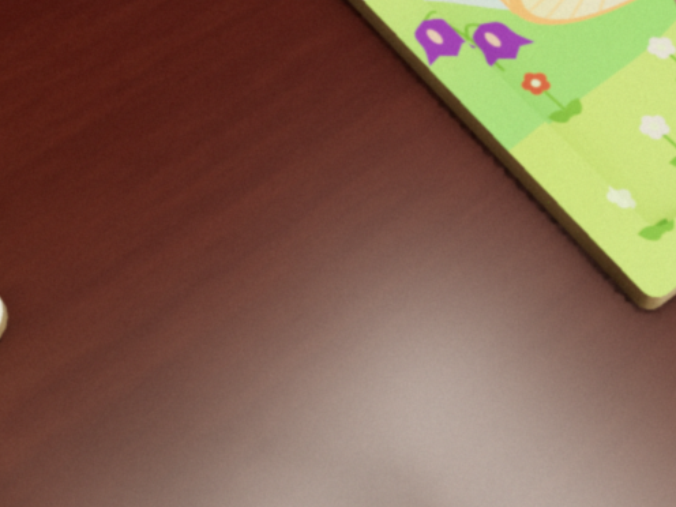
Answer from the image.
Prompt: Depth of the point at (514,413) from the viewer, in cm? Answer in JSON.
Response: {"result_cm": 16.4}

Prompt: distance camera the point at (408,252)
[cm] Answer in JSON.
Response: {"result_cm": 18.1}

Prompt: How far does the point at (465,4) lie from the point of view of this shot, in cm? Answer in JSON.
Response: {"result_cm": 20.7}

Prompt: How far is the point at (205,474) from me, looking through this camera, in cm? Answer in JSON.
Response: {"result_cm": 16.1}

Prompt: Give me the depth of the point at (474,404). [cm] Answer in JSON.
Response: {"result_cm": 16.6}

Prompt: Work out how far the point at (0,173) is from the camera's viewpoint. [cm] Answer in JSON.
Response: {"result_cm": 19.3}

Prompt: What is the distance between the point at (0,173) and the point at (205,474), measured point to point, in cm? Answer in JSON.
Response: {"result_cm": 7.6}

